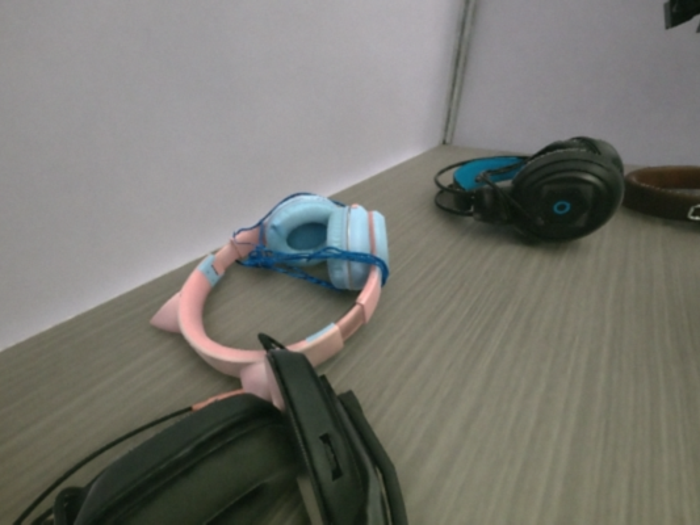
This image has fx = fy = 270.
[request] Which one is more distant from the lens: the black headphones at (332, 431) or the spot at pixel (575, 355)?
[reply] The spot at pixel (575, 355)
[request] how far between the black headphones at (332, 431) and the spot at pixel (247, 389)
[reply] 94 mm
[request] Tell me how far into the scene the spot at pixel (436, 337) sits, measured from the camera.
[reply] 235 mm
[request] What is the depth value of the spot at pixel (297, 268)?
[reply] 319 mm
